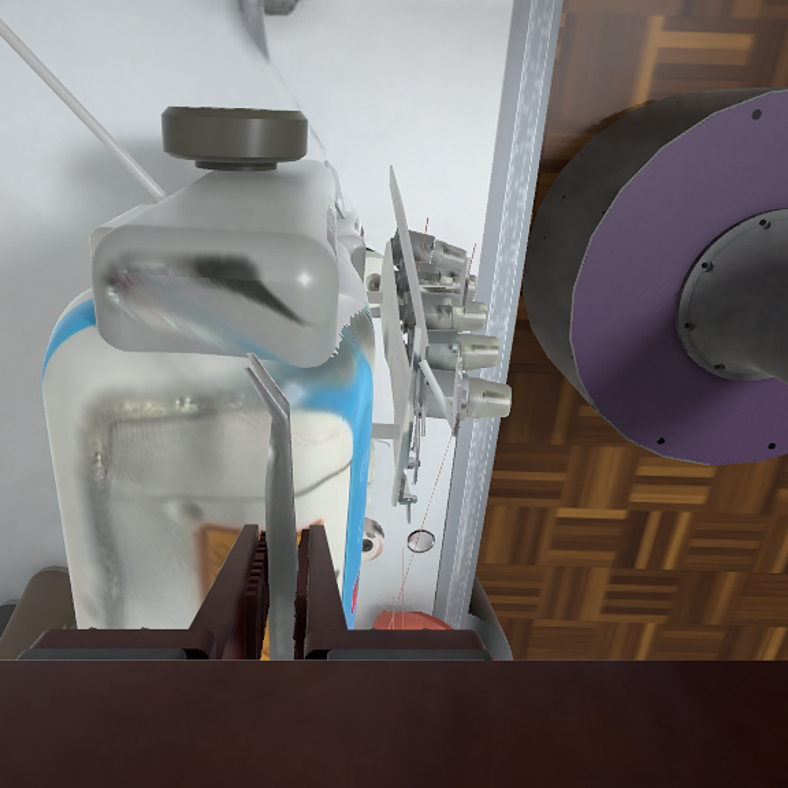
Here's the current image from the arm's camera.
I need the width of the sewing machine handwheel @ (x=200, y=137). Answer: Approx. 1.2 inches
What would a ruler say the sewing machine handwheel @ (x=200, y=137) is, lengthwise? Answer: Approx. 2.9 inches
